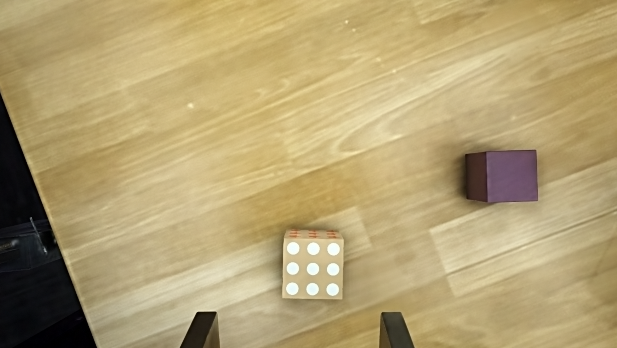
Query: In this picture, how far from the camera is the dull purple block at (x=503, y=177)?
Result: 19.3 cm
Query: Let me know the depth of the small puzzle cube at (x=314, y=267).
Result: 18.9 cm
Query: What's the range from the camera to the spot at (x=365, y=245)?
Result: 21.9 cm
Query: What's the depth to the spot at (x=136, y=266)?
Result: 21.9 cm
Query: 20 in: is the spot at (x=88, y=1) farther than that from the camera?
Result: nope
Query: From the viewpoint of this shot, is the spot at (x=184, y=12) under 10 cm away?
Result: nope
